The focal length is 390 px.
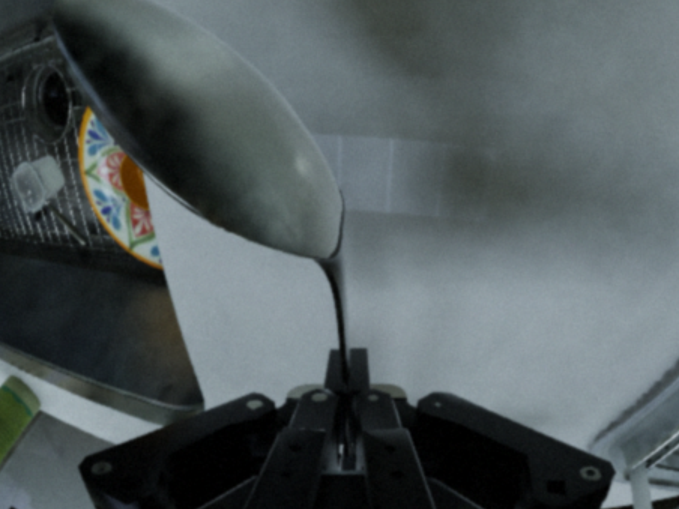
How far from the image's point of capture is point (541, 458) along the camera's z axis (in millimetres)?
73

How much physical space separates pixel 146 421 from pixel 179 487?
288 mm

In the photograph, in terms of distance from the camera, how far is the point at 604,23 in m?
0.112

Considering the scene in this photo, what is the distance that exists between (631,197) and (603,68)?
0.205 feet

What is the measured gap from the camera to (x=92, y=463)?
0.232ft

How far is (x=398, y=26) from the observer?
13.3 centimetres

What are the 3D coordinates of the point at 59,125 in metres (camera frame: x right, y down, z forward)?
(-0.433, -0.199, 0.468)

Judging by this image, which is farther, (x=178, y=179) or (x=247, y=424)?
(x=247, y=424)

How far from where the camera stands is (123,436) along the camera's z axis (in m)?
0.357

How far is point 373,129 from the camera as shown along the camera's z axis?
0.156 metres

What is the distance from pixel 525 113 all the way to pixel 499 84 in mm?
16

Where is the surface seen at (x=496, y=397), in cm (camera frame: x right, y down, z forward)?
(9.9, 9.1, 22.1)

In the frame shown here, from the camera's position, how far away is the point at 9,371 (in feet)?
1.213

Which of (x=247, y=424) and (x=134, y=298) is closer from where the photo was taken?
(x=247, y=424)

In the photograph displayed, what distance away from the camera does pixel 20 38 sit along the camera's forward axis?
0.376 m

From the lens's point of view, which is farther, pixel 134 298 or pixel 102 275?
pixel 102 275

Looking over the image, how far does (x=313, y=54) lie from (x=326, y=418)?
0.134 meters
